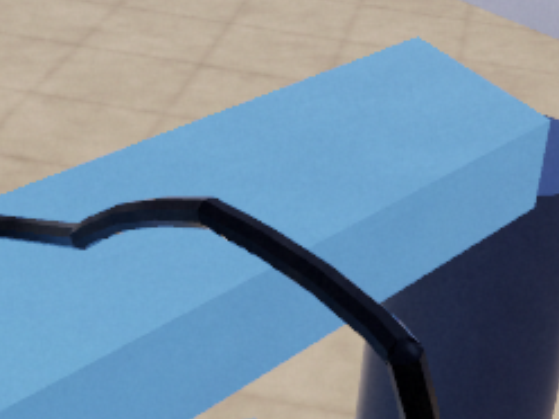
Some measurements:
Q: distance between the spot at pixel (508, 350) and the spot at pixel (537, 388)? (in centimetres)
3.4cm

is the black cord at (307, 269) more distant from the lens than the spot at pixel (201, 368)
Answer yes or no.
No

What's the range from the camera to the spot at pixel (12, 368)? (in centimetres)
33.1cm

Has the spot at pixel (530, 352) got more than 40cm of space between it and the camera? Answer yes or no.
Yes

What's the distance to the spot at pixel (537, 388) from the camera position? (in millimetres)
589mm

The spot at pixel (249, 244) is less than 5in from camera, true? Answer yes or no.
No

